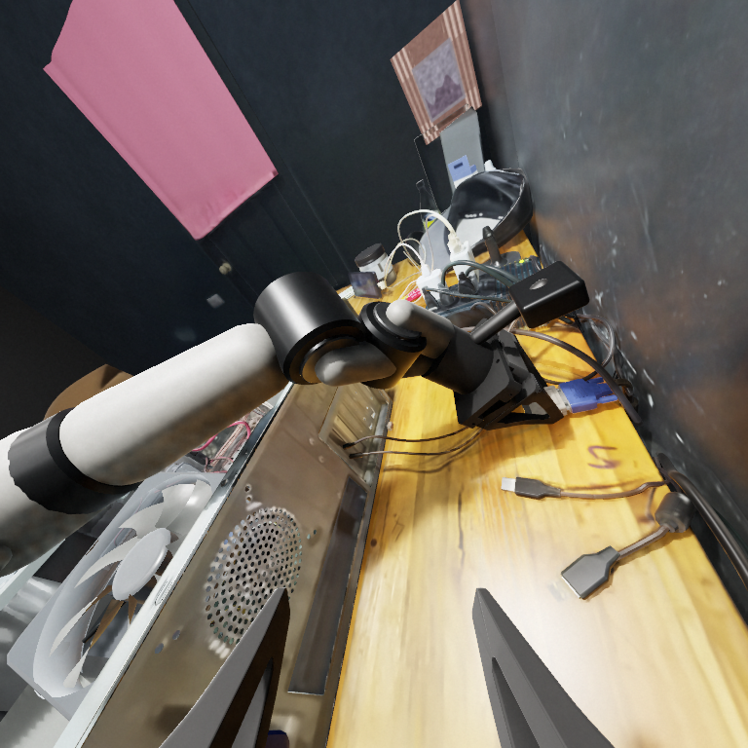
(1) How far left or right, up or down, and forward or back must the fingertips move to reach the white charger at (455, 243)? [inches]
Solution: 4.7 inches right, 6.0 inches up and 15.3 inches forward
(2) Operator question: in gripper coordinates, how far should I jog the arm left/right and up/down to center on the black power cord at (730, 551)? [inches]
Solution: 8.6 inches right and 2.3 inches down
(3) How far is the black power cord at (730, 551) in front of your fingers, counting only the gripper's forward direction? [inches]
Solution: approximately 2.4 inches
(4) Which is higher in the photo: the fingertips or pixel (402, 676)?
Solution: the fingertips
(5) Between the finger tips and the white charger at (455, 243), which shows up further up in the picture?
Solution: the white charger at (455, 243)
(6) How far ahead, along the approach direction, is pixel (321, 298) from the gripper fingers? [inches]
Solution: approximately 4.7 inches
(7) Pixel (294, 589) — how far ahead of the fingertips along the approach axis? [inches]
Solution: approximately 3.3 inches
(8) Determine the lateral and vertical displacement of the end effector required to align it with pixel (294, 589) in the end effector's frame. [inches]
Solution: 2.5 inches left and 5.0 inches down
